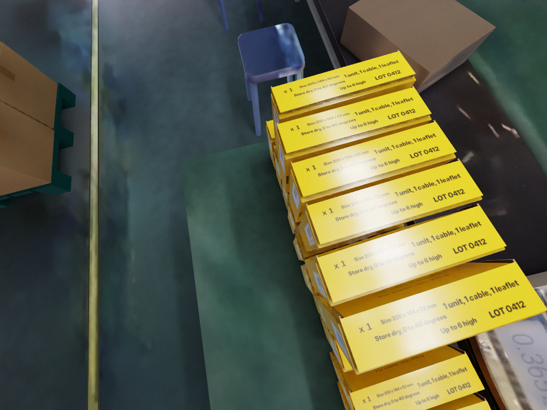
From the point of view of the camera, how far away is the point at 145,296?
3.887 ft

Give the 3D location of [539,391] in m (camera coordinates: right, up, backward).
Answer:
(0.444, -0.312, -0.324)

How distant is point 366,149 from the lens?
0.25 metres

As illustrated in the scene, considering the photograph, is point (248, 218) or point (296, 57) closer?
point (248, 218)

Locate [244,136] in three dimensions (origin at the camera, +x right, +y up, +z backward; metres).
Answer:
(-0.214, 0.505, -1.429)

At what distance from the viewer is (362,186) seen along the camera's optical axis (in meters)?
0.25

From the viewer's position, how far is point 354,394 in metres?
0.31

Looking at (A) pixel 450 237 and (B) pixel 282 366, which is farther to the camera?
(B) pixel 282 366

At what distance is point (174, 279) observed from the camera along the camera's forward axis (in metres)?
1.20

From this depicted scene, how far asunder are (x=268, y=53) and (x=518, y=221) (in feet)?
3.83

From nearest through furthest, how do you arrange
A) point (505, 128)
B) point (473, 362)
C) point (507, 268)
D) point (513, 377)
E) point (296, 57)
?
point (507, 268), point (513, 377), point (473, 362), point (505, 128), point (296, 57)

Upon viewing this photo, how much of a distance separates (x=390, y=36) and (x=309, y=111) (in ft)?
1.45

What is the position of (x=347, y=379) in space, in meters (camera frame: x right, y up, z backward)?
(0.129, -0.304, -0.339)

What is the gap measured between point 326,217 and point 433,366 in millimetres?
318

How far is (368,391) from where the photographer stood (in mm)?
306

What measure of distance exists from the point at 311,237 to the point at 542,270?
0.57 metres

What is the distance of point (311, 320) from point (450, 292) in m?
0.34

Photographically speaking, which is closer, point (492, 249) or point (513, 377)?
point (492, 249)

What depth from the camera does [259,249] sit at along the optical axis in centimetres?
51.7

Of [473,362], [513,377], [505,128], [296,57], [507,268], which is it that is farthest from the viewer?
[296,57]

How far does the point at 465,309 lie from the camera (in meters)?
0.20

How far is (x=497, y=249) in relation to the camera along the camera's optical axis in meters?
0.21

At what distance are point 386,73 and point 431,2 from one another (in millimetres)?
495
